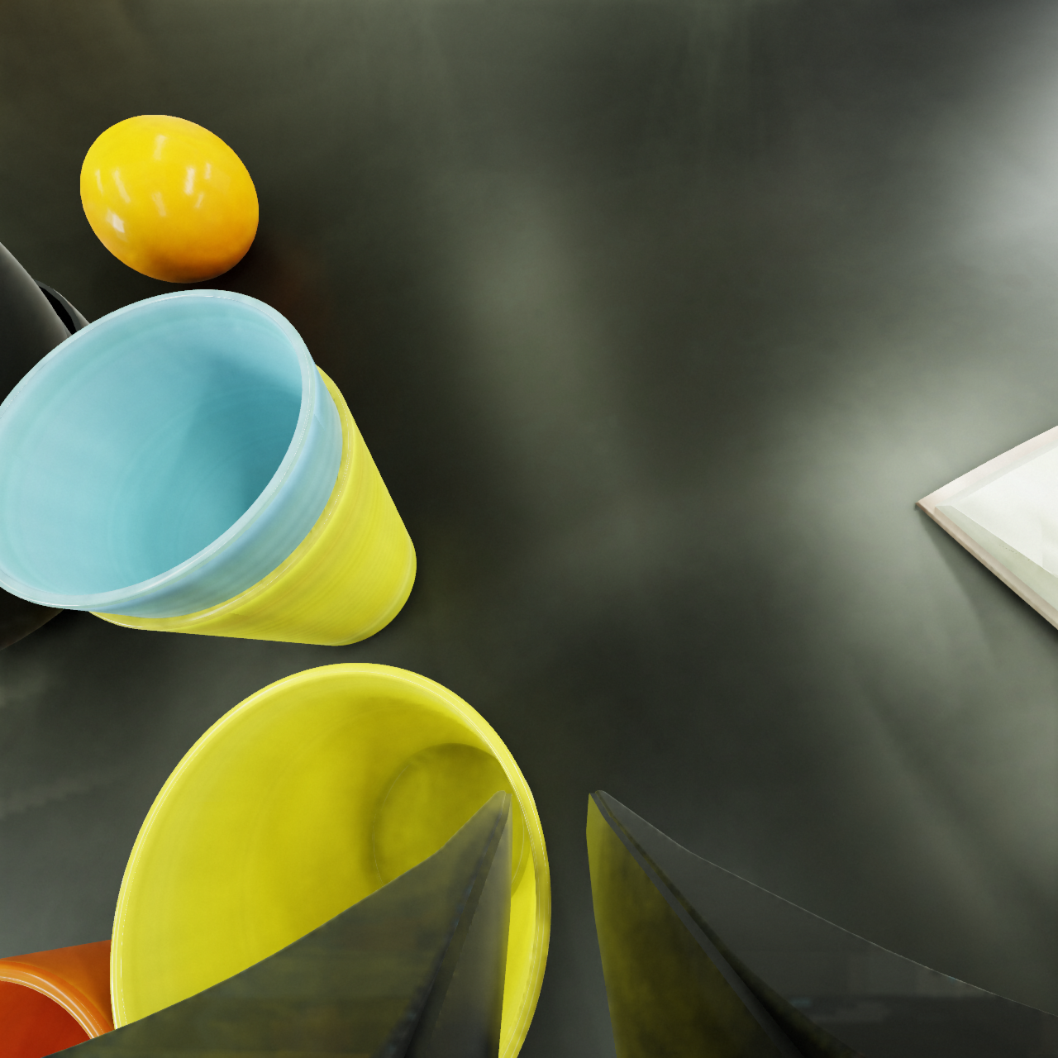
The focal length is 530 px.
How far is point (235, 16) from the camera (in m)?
0.400
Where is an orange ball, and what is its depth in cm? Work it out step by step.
Location: (156, 168)
Endpoints: (121, 261), (217, 137)
Span in pixels = √((217 − 121)² + (261 − 137)²) = 157 px
Physical span ≈ 7.5 cm
Depth = focal length × physical span / span in pixels = 530 × 7.5 / 157 = 25.3 cm
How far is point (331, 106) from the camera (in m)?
0.335
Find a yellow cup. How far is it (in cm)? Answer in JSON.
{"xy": [310, 588], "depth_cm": 13.0}
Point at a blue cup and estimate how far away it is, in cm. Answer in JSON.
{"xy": [207, 500], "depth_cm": 16.9}
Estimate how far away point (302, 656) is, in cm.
19.6
